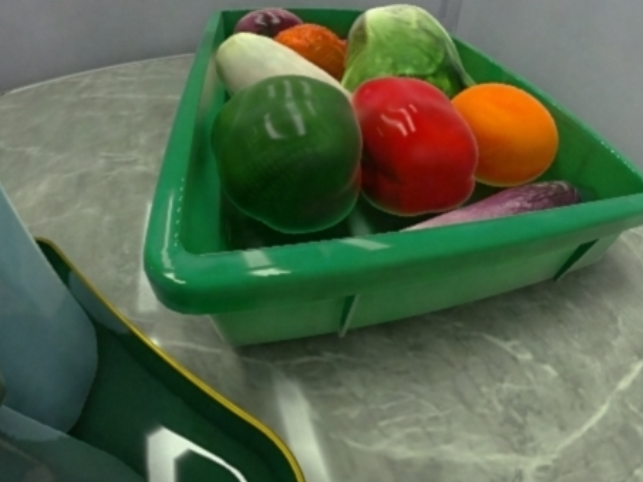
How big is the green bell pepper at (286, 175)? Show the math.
Actual span ≈ 7.3 cm
Endpoints: (286, 74), (286, 233)
Span in the image = 233 − 74 = 159 px
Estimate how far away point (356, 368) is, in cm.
13.4
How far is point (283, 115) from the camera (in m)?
0.138
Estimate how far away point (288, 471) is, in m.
0.085
